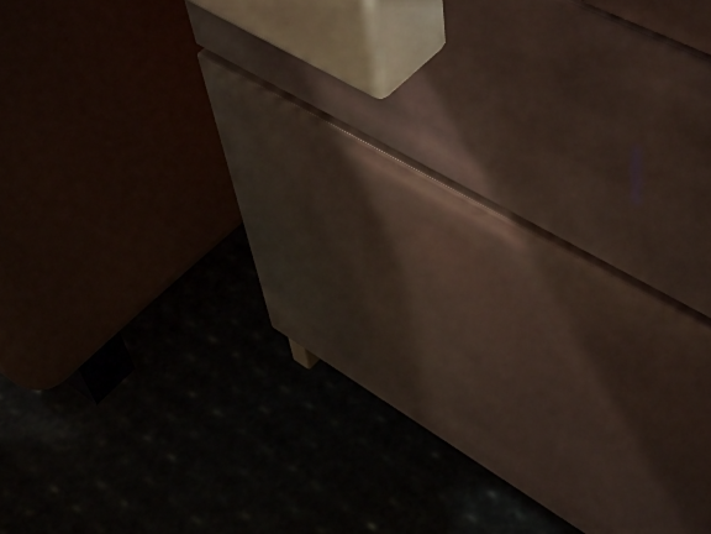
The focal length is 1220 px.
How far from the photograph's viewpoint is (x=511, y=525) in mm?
909

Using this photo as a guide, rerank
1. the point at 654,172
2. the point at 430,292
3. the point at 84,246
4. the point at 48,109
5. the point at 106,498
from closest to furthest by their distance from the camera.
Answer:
the point at 654,172 < the point at 430,292 < the point at 48,109 < the point at 84,246 < the point at 106,498

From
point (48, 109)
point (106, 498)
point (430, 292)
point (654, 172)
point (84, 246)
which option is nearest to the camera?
point (654, 172)

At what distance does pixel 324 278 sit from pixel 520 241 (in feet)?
0.75

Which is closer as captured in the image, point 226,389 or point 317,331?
point 317,331

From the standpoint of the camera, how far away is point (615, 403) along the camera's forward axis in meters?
0.69

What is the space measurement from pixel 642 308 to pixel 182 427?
0.49 m

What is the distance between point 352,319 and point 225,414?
0.20 m

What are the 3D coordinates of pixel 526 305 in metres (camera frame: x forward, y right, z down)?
(0.683, 0.096, 0.022)

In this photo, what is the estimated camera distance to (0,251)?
0.83 metres

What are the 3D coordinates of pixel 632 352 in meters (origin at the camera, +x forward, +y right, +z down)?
(0.641, 0.146, 0.045)

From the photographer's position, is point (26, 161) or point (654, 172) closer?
point (654, 172)

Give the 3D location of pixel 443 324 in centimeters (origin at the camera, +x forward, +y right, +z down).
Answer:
(76.6, 5.5, 3.6)

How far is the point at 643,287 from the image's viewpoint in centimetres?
60.2

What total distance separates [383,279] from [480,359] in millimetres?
81

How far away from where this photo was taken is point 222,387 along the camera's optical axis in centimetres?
101.9

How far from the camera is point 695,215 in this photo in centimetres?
53.6

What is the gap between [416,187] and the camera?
0.68 m

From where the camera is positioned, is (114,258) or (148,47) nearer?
(148,47)

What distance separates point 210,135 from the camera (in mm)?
943

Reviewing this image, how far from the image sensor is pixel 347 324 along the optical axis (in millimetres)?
867

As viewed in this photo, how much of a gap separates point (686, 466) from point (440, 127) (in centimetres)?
23.7

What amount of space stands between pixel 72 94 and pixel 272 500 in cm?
34.5
